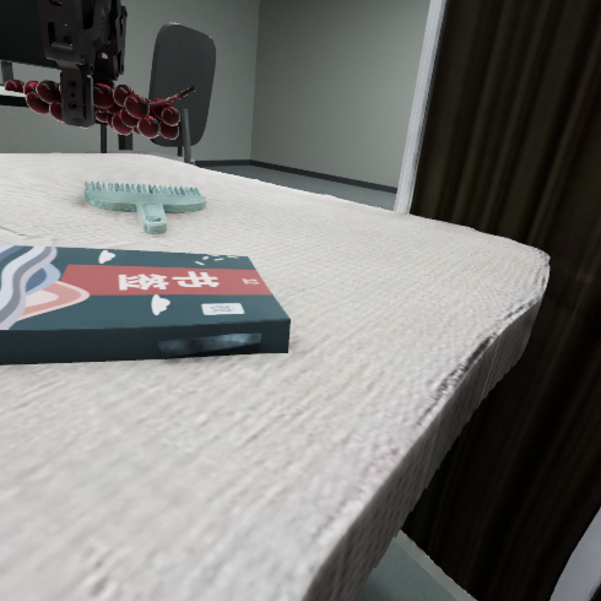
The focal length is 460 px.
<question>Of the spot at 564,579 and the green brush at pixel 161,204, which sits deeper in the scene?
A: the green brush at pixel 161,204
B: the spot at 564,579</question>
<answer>B</answer>
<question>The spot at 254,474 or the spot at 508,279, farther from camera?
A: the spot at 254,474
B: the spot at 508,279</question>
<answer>B</answer>
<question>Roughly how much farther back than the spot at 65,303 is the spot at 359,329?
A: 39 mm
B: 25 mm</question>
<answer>A</answer>
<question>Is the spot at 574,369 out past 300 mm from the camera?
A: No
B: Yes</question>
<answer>B</answer>
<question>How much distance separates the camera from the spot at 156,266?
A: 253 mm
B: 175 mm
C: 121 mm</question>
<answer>A</answer>
